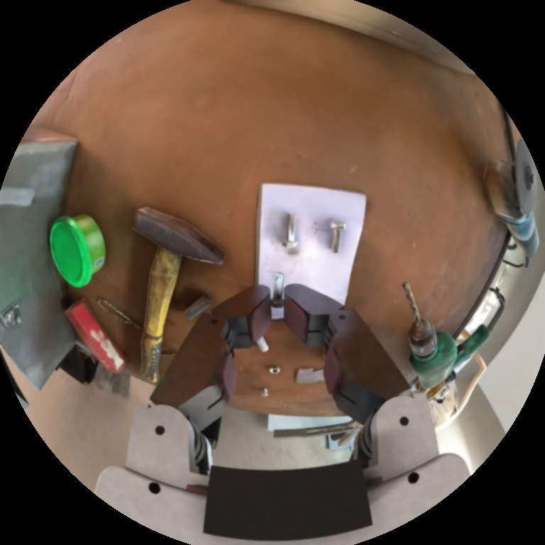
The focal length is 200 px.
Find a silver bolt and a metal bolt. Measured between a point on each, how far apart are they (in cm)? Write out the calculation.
Silver bolt: pixel (279, 276), depth ≈ 16.7 cm
Metal bolt: pixel (286, 243), depth ≈ 17.7 cm
Gap in the image plane ≈ 3.0 cm
Depth gap = 17.7 − 16.7 = 1.0 cm
Total distance = √(gap in the image plane² + depth gap²) = √(3.0² + 1.0²) = 3.2 cm
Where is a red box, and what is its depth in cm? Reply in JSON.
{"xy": [95, 338], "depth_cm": 23.5}
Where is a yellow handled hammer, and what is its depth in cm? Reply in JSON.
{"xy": [172, 236], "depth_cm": 16.4}
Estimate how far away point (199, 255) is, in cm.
17.2
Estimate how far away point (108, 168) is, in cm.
14.8
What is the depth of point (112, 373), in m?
0.733
